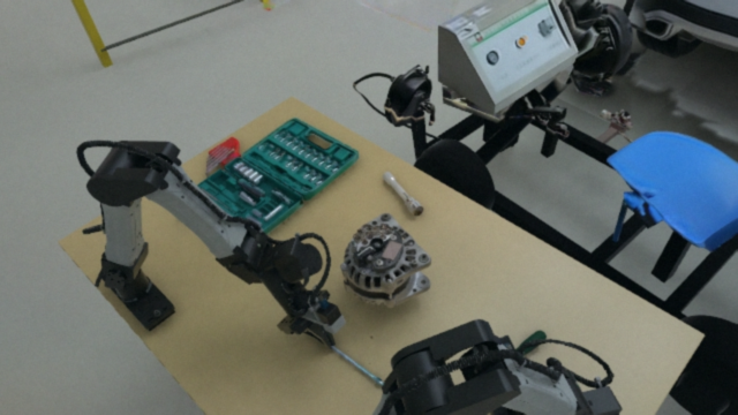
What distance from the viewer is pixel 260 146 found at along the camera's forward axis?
148.2cm

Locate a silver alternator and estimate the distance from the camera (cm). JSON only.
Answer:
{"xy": [389, 280], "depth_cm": 103.5}

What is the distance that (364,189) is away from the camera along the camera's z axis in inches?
54.40

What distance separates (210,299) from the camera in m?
1.191

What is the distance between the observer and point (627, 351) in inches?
41.21

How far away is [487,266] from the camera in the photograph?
119.9cm

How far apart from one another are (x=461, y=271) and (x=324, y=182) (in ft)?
1.331

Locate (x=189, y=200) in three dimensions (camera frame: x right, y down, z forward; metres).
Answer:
(-0.290, -0.012, 0.907)

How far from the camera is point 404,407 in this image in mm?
655

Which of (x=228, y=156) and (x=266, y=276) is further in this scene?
(x=228, y=156)

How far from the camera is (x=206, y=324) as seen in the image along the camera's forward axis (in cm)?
114.8

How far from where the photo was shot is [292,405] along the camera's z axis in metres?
1.019

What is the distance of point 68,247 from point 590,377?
1.168 metres

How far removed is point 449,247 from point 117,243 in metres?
0.674

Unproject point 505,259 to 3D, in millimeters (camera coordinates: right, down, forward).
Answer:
(294, 113, 1208)

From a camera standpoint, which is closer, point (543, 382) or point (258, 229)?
point (543, 382)

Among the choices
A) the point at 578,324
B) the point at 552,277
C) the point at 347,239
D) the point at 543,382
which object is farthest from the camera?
the point at 347,239

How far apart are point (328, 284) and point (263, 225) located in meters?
0.226
